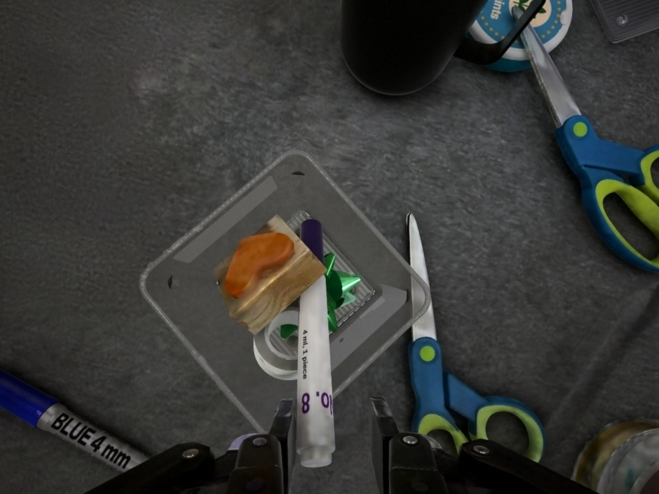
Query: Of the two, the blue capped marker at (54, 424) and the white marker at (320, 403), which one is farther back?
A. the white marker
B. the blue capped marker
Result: B
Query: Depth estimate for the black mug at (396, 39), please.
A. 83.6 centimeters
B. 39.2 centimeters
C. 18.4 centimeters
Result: C
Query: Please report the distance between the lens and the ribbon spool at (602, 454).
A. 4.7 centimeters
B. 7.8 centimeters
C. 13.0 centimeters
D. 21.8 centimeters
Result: D
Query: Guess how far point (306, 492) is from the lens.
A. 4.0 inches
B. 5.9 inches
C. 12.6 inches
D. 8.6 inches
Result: D
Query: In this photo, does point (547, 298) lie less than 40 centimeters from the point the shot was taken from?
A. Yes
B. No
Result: A
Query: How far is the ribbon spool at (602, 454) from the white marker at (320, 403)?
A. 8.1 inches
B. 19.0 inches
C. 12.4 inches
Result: A
